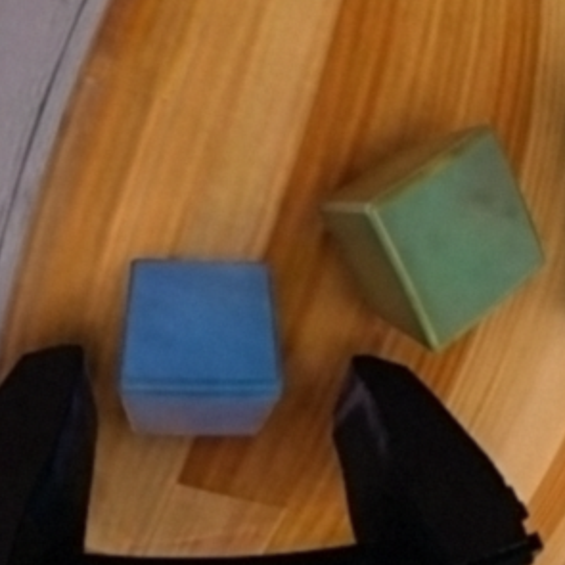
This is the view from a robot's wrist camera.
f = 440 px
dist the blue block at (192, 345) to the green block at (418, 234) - 4.4 cm.
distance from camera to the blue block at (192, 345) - 7.9 cm.
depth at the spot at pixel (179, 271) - 8.8 cm.
